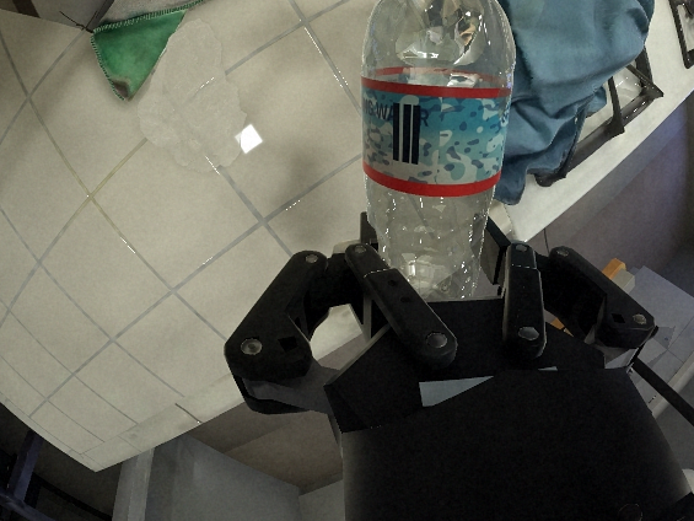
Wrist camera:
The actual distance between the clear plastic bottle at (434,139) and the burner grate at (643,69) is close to 43.0 centimetres.
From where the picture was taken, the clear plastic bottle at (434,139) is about 10.3 centimetres away.
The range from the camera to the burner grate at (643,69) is 24.9 centimetres.
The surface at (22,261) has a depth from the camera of 22.5 centimetres.
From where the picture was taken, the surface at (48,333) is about 26.6 centimetres away.
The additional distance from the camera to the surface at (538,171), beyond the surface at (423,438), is 22.3 centimetres.
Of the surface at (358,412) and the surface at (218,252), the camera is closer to the surface at (358,412).
